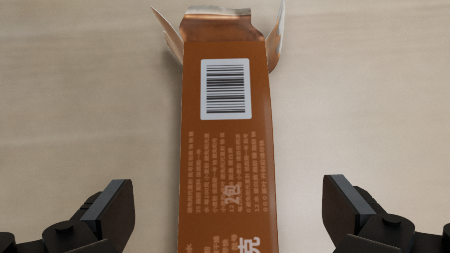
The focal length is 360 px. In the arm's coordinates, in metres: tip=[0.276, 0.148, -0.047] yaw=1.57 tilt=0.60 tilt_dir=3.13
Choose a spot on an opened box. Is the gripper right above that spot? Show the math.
Opened box: at (226, 199)
Going straight down, the gripper lands at: (228, 206)
Offset right in the image ~ -0.001 m
Offset up in the image ~ 0.003 m
Image right, in the arm's axes = (cos(yaw), sin(yaw)) = (cos(1.57), sin(1.57)) = (0.001, 1.000)
Image up, in the arm's axes = (-sin(yaw), cos(yaw)) = (-1.000, 0.001)
Move = offset right * image right + offset up * image up = -0.001 * (0.001, 1.000) + 0.003 * (-1.000, 0.001) = (-0.003, -0.001) m
Target = tip + move = (0.276, 0.148) + (-0.003, -0.001) = (0.273, 0.147) m
Length of the move = sqrt((-0.003)**2 + (-0.001)**2) = 0.003 m
Lined up (within 0.02 m)? 0.003 < 0.02, so yes
